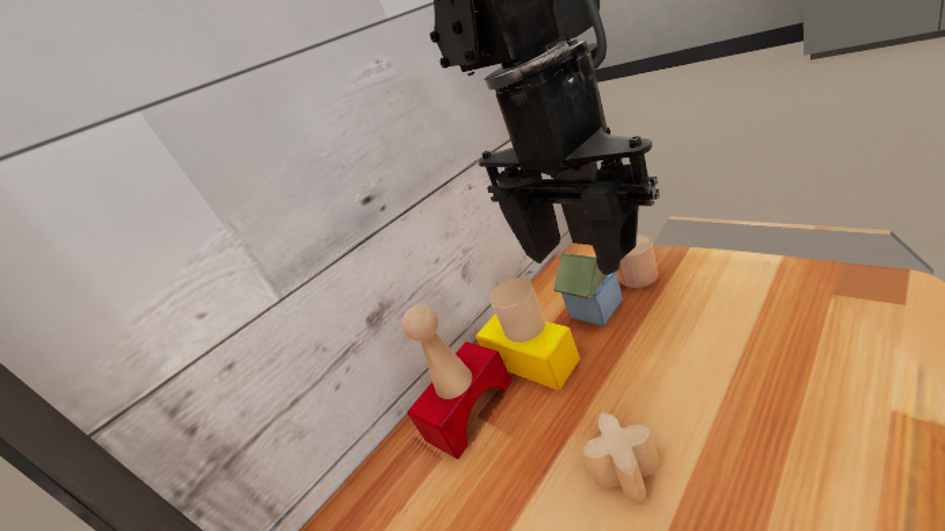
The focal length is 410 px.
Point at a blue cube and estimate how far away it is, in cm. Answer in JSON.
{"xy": [598, 315], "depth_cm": 28.5}
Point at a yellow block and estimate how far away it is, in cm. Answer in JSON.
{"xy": [547, 367], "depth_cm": 24.8}
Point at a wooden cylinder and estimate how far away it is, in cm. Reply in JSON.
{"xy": [522, 302], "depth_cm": 24.9}
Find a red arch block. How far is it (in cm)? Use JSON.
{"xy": [445, 432], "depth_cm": 23.1}
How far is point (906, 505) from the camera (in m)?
0.156
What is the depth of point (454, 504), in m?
0.220
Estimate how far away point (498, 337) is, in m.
0.275
